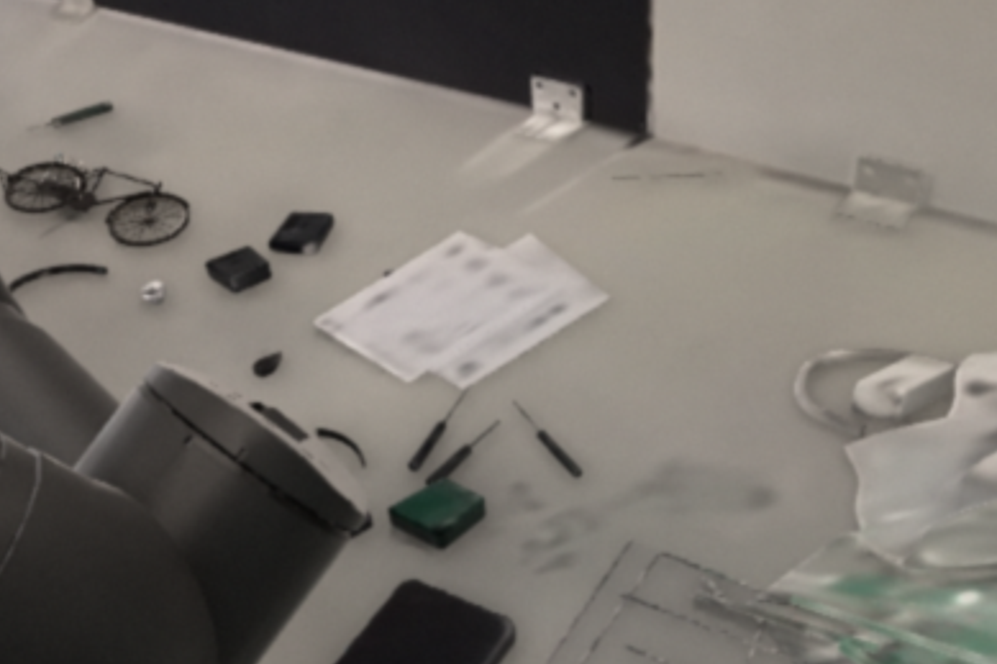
- What depth does the camera see the dark green box seen at (x=436, y=508) at?
[A] 746 millimetres
[B] 1231 millimetres
- A
- which one closer to camera, the black bicycle model seen at (x=70, y=198) or the white papers seen at (x=403, y=332)?
[A] the white papers
[B] the black bicycle model
- A
- need distance the black bicycle model seen at (x=70, y=198) to the white papers seen at (x=403, y=332)
[A] 1079 millimetres
[B] 609 millimetres
[C] 344 millimetres
- C
- 80 millimetres wide hole, the dark green box seen at (x=436, y=508) pass or not
[A] Yes
[B] No
- A
